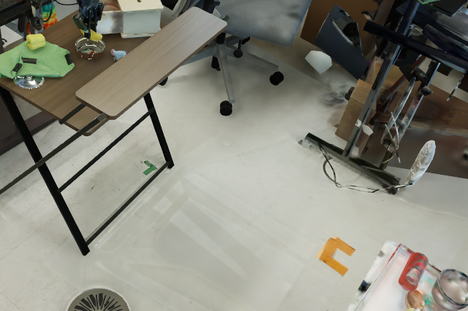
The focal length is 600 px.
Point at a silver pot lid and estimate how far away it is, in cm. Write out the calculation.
Pixel: (28, 82)
Endpoints: (14, 82), (44, 82)
Apparent size = 44 - 14 = 30 px
Real size ≈ 9.3 cm
Depth = focal length × real size / apparent size = 600 × 9.3 / 30 = 186.0 cm
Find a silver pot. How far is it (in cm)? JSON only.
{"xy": [84, 44], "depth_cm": 207.2}
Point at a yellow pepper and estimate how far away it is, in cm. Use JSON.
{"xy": [32, 44], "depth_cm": 199.1}
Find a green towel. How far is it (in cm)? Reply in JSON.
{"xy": [53, 59], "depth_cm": 200.0}
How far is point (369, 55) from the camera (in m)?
3.45
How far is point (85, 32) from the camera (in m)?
1.97
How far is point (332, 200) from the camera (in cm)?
267.2
